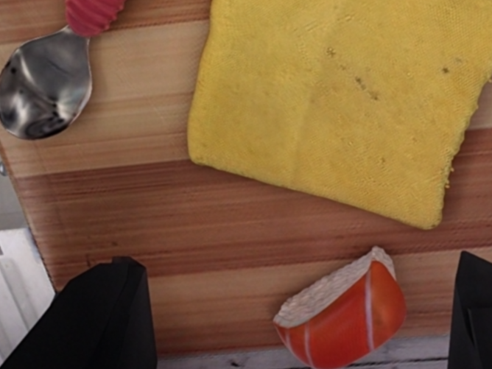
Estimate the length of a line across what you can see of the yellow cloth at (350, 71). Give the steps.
True span ≈ 10.2 cm
Opposite edges: (209, 30), (477, 108)
Span in the image = √((477 − 209)² + (108 − 30)²) = 279 px
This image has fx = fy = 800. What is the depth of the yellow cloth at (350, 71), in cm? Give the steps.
Distance from the camera = focal length × true span / span in the image = 800 × 10.2 / 279 = 29.2 cm
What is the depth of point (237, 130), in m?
0.30
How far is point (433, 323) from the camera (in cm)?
36.4
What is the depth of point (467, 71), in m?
0.29
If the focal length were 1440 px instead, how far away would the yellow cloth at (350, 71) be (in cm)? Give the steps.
Distance from the camera = focal length × true span / span in the image = 1440 × 10.2 / 279 = 52.6 cm
